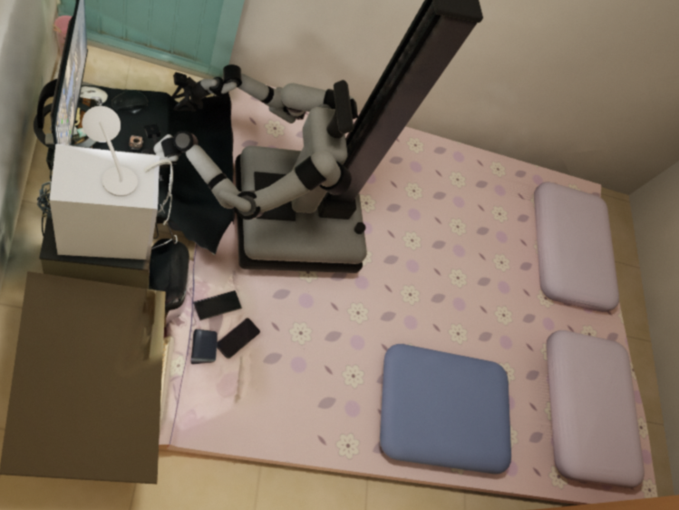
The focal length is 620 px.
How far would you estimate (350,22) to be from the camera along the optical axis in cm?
247.7

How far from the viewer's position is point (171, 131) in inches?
91.11

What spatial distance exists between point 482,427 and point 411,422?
0.298m

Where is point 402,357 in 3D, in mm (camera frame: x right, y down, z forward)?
(242, 392, 2342)

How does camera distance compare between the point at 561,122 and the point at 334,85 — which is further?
the point at 561,122

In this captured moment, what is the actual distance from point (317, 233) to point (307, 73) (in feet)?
2.776

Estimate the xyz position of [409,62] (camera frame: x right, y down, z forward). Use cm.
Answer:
(18.8, -51.8, 165.9)

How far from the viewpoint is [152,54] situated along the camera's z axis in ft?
8.734

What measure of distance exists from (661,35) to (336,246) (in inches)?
59.56

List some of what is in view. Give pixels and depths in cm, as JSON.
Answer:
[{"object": "blue square slab", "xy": [445, 415], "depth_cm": 229.8}, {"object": "tall black smartphone", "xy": [213, 305], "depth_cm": 225.5}, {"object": "monitor", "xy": [74, 60], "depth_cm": 189.8}, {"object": "white box", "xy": [130, 227], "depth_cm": 176.7}, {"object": "navy blue rounded block", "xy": [207, 348], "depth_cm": 216.6}]

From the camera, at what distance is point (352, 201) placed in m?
2.314

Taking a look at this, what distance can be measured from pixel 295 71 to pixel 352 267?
3.135 feet

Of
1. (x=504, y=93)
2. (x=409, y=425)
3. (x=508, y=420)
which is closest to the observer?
(x=409, y=425)

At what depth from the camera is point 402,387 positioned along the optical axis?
2289 mm

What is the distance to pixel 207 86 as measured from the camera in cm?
216.6

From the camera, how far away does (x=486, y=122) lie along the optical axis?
2.933 metres

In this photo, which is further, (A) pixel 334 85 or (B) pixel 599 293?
(B) pixel 599 293

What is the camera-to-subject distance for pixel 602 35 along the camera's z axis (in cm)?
242.7
